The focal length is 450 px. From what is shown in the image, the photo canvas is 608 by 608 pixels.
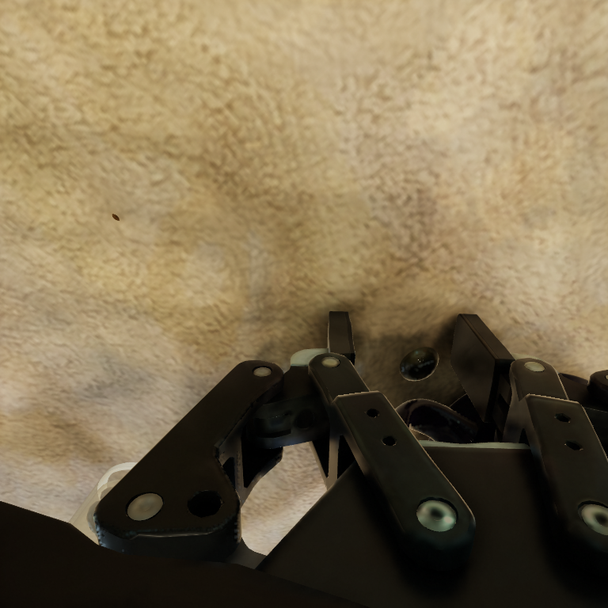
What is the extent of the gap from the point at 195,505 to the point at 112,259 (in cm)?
10.3

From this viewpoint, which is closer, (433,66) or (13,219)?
(433,66)

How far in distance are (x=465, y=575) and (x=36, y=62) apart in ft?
0.508

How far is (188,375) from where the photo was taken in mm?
184

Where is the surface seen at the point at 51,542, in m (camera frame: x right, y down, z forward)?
(-0.015, 0.015, 0.028)

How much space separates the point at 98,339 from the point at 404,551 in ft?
0.476

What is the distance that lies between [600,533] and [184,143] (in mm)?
133

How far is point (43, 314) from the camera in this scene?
171mm

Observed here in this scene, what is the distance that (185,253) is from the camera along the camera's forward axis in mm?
154

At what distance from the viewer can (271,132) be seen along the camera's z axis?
134 mm

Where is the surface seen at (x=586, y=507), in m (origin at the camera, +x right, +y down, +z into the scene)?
(0.045, 0.032, 0.072)

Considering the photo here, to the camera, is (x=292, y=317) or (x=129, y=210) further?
(x=292, y=317)

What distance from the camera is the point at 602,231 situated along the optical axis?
144 mm

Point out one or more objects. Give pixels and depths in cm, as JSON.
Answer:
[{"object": "glass bead", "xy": [410, 368], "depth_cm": 17.2}]

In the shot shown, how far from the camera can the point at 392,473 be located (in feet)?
0.254

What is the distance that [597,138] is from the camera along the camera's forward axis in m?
0.131

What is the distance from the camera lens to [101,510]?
7.5 cm

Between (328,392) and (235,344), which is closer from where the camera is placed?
(328,392)
